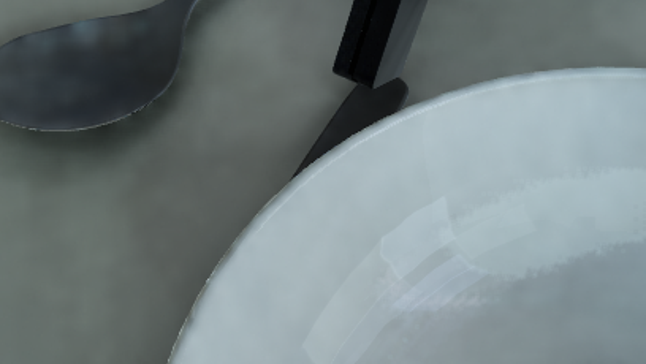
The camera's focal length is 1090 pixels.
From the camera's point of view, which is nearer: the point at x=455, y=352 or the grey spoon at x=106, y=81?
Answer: the point at x=455, y=352
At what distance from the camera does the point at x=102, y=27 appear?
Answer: about 29.6 cm
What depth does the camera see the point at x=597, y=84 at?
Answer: about 22.4 cm
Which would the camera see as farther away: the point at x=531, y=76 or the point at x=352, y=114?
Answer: the point at x=352, y=114
